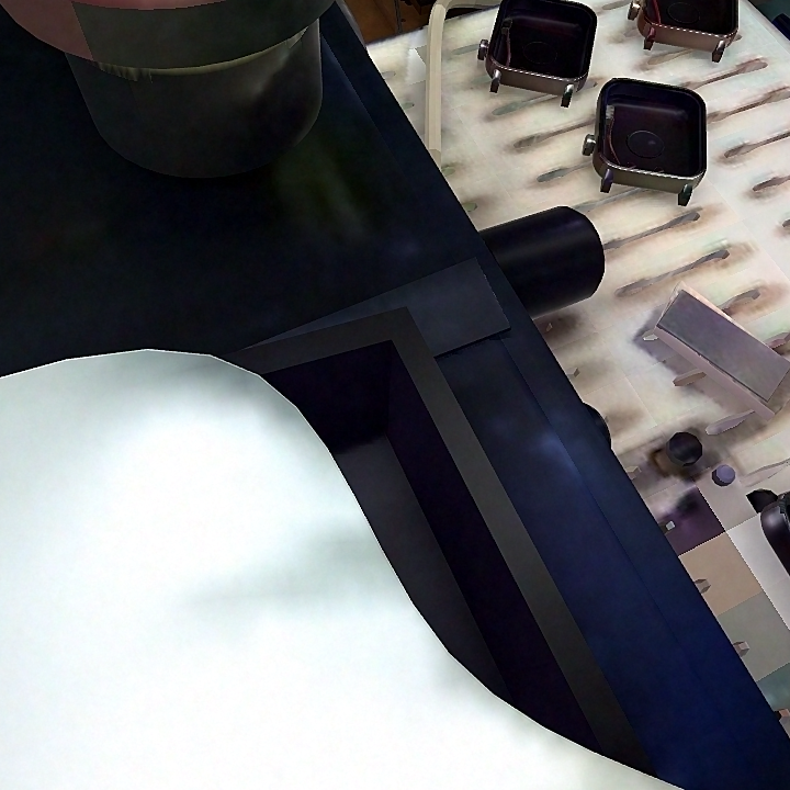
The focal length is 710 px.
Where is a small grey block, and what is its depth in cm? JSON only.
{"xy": [764, 373], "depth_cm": 20.4}
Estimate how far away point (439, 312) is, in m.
0.139
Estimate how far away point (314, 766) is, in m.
0.054
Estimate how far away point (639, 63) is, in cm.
26.8
